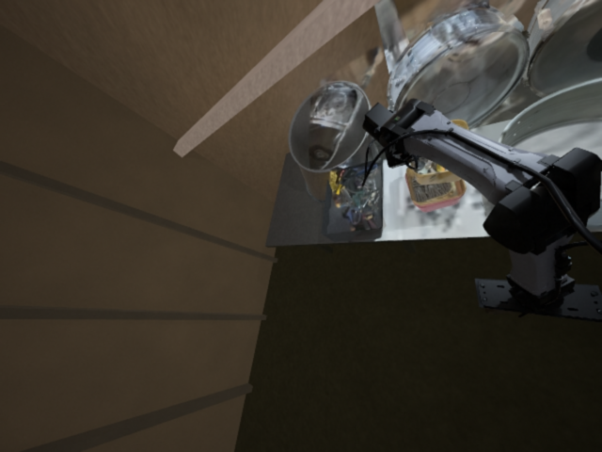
- the surface at 516,243 depth from viewpoint: 10.6 inches
- the grey round container at 316,137 → the black toolbox at 334,227 length: 18.4 inches
- the large clear head drum at 479,79 to the surface at 504,180 dist: 23.0 inches
- the black toolbox at 334,227 observed depth: 33.9 inches
- the surface at 516,243 → the surface at 458,185 length: 18.1 inches
- range to the grey round container at 316,137: 37.1 inches
- sensor-to-large clear head drum at 479,79 distance: 22.5 inches
